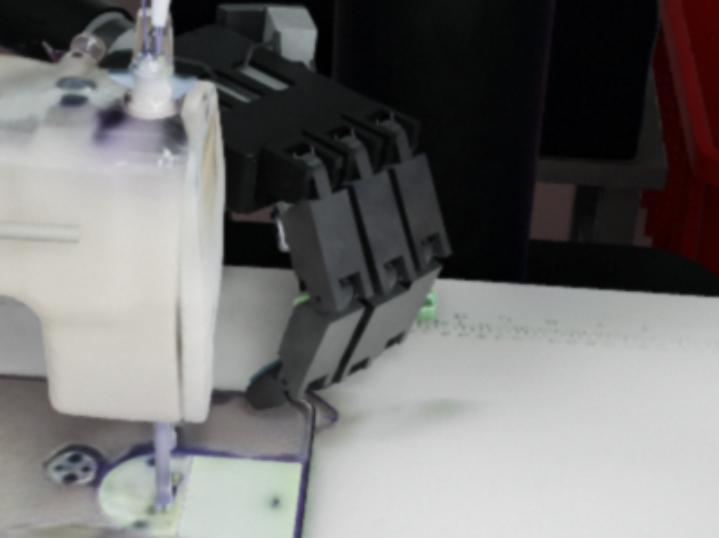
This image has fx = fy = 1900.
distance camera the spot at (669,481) about 97.1 cm
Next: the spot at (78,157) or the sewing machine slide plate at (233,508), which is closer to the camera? the spot at (78,157)
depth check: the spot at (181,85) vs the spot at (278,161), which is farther the spot at (278,161)
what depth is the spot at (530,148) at about 138.9 cm
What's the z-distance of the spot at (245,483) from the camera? about 95.3 cm
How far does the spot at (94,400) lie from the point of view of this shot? about 87.0 cm
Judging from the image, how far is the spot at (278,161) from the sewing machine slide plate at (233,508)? about 17.3 cm
